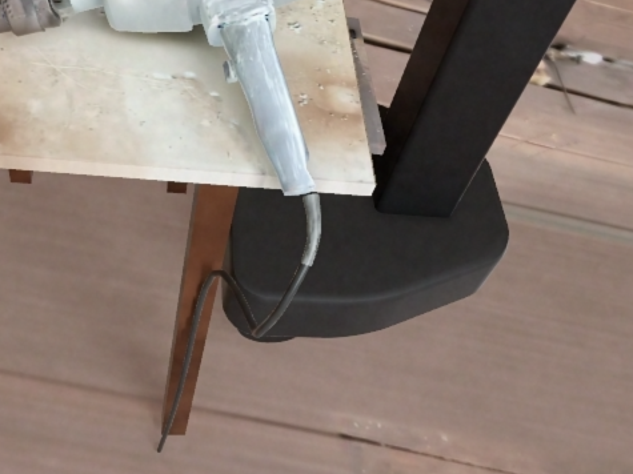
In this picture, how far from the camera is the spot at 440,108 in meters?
Roughly 1.31 metres
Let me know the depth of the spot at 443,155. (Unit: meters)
Roughly 1.41 metres
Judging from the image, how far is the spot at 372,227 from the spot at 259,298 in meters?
Roughly 0.29 metres
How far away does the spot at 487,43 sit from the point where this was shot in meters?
Roughly 1.20 metres
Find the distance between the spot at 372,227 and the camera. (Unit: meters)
Roughly 1.51 metres
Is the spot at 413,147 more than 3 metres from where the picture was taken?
Nope
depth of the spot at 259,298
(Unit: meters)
Roughly 1.36 metres
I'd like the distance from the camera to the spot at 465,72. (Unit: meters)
Roughly 1.25 metres
